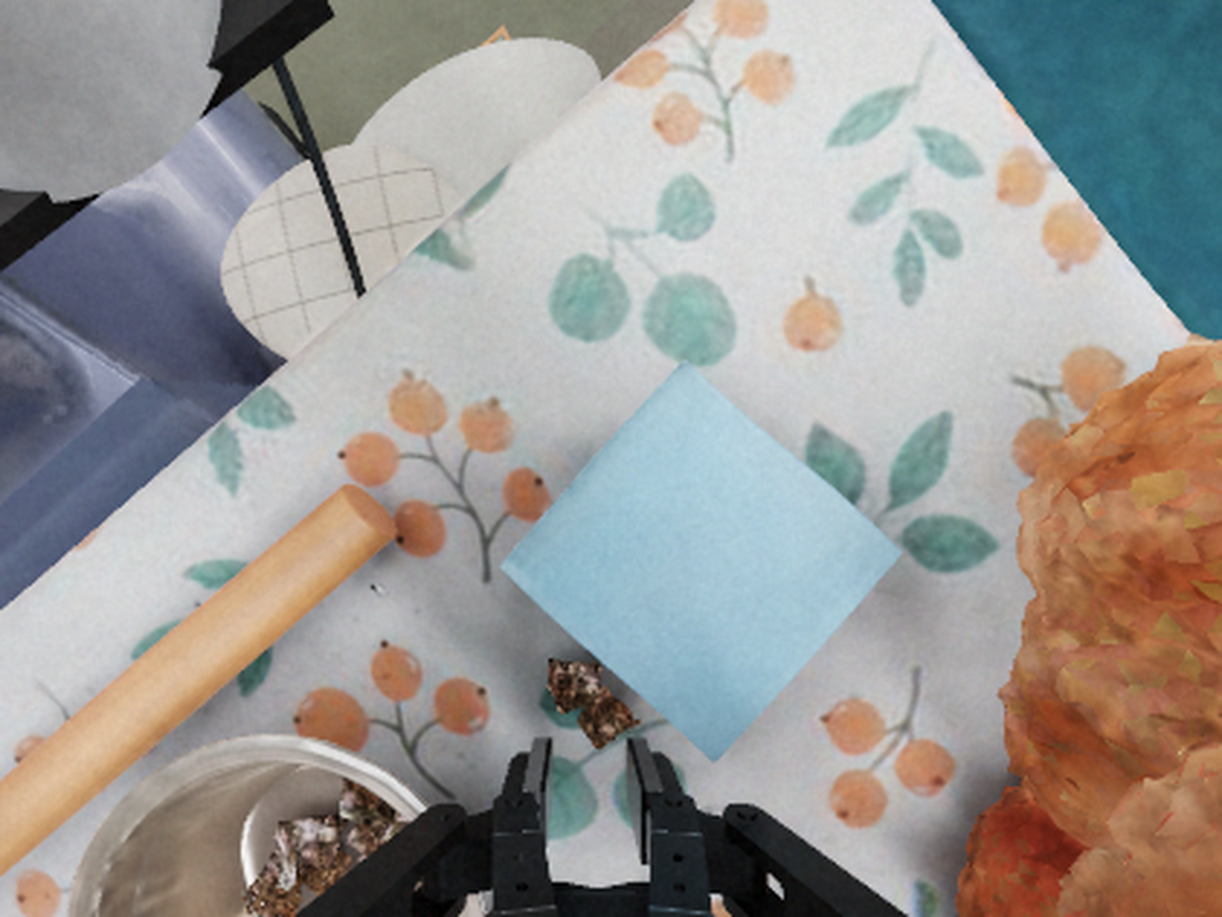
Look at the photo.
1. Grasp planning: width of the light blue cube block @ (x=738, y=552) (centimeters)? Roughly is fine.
7
